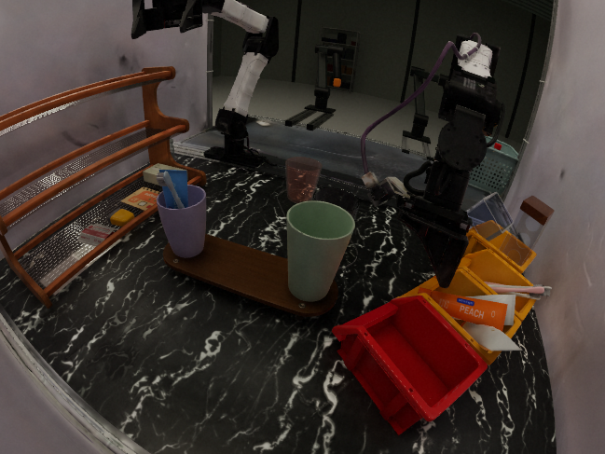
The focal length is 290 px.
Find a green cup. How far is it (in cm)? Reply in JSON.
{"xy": [314, 258], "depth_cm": 35.4}
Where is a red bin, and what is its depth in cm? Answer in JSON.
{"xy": [426, 371], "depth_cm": 35.2}
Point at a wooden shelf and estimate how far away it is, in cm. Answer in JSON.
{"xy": [57, 271], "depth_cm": 43.8}
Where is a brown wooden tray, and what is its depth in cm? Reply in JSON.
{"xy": [223, 257], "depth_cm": 48.3}
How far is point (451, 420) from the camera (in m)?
0.288
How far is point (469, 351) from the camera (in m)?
0.293
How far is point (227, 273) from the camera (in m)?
0.454
